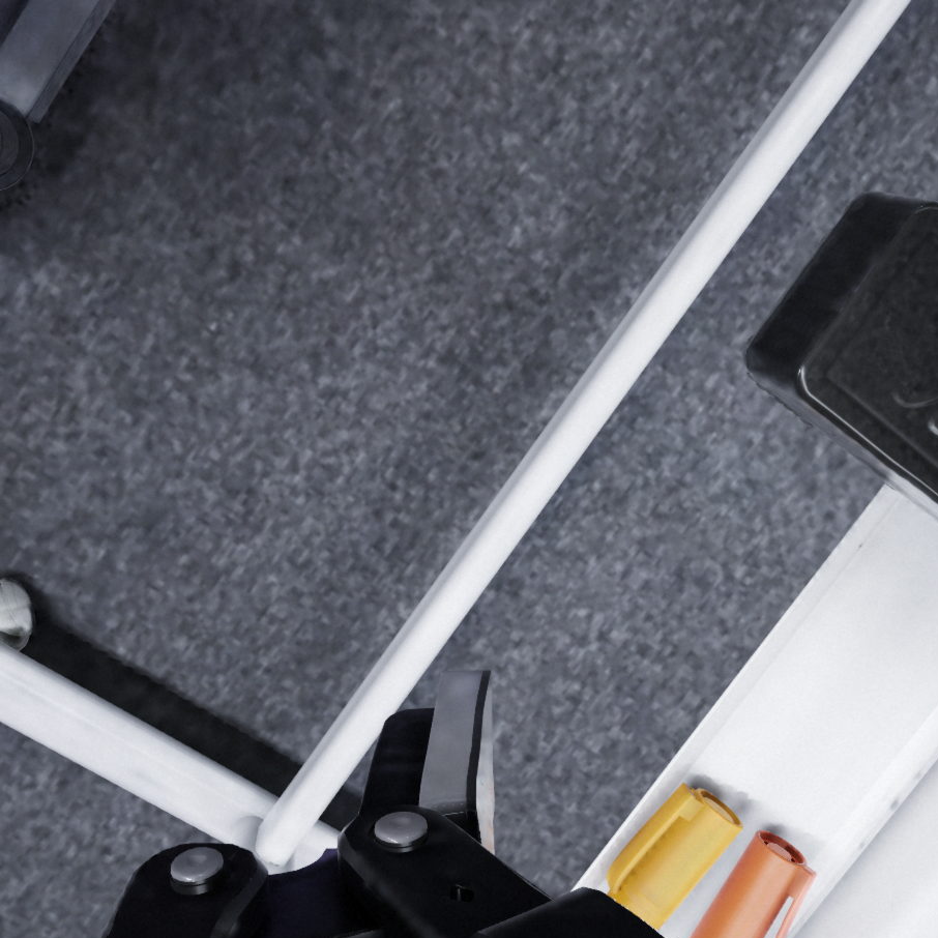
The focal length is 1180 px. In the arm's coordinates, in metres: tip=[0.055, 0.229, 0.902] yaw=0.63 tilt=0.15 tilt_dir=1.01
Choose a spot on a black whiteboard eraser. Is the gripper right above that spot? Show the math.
Black whiteboard eraser: at (935, 415)
Going straight down, the gripper lands at: (435, 294)
Error right in the image ≈ 0.069 m
Error up in the image ≈ 0.024 m (as if seen from straight overhead; perspective puts the point's pixel below the landing spot)
Image right, in the arm's axes = (cos(yaw), sin(yaw)) = (cos(0.63), sin(0.63)) = (0.808, 0.589)
Image up, in the arm's axes = (-sin(yaw), cos(yaw)) = (-0.589, 0.808)
Move = error right * image right + error up * image up = 0.069 * (0.808, 0.589) + 0.024 * (-0.589, 0.808) = (0.042, 0.060) m
Goal = tip + move = (0.055, 0.229) + (0.042, 0.060) = (0.097, 0.289) m
Length of the move = sqrt(0.042^2 + 0.060^2) = 0.073 m
Lined up (within 0.02 m)? 0.073 >= 0.02, so no
